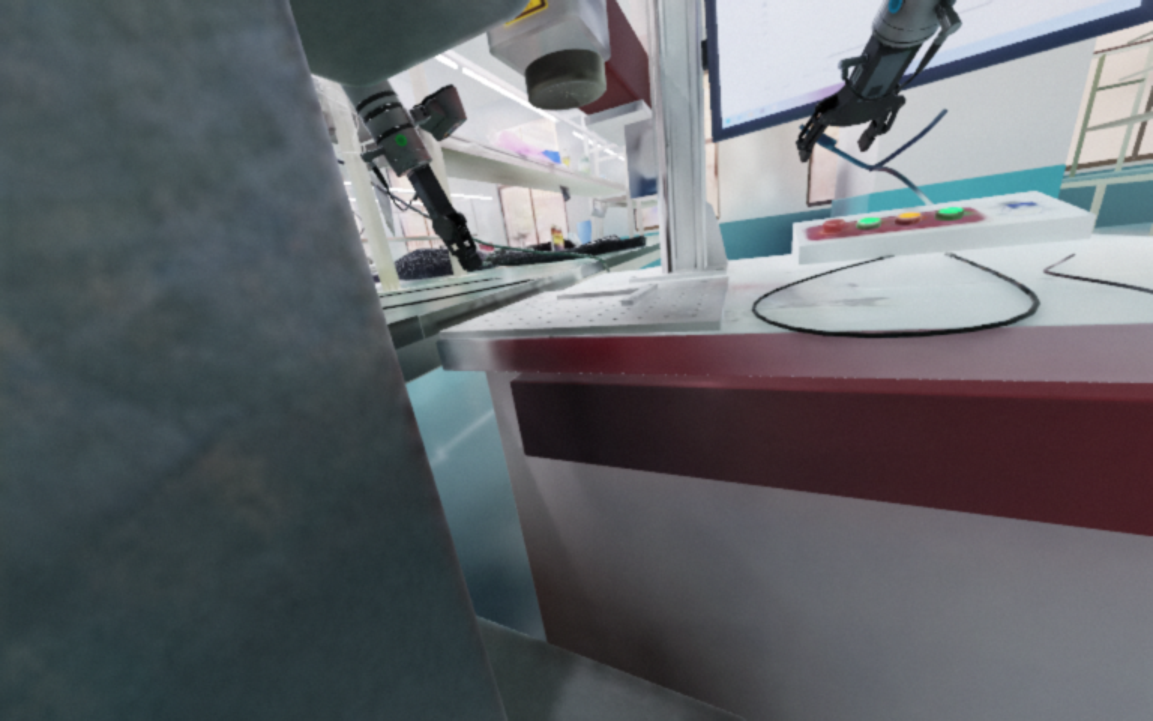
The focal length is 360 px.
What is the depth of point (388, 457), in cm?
14.3
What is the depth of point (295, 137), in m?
0.113
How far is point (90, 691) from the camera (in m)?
0.078
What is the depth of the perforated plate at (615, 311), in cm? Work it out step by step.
True size ≈ 31.7 cm
Opposite edges: (452, 325), (724, 303)
Apparent size = √((724 - 452)² + (325 - 303)²) = 273 px
Depth = focal length · true size / apparent size = 360 · 31.7 / 273 = 41.8 cm
